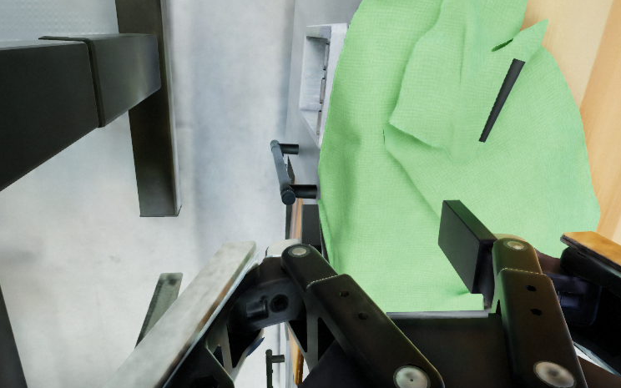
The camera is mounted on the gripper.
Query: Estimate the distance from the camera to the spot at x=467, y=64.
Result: 21.1 centimeters
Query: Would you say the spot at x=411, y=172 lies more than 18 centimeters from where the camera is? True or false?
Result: true
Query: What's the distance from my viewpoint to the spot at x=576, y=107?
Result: 24.0 centimeters
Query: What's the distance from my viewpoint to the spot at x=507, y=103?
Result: 22.9 centimeters
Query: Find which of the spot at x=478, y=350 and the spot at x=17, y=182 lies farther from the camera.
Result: the spot at x=17, y=182
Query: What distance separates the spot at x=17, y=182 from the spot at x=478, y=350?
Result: 91.7 centimeters
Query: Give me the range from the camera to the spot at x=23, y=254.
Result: 82.1 centimeters
